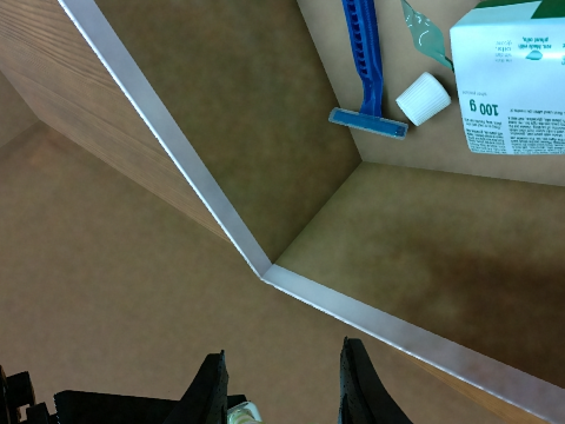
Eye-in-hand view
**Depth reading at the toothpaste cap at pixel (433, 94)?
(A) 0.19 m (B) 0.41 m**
(A) 0.19 m

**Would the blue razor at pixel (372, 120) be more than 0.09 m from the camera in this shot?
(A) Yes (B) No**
(A) Yes

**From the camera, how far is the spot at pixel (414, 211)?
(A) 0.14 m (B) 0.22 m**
(B) 0.22 m

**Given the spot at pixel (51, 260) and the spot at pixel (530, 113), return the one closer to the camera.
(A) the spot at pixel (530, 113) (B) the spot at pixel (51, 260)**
(A) the spot at pixel (530, 113)

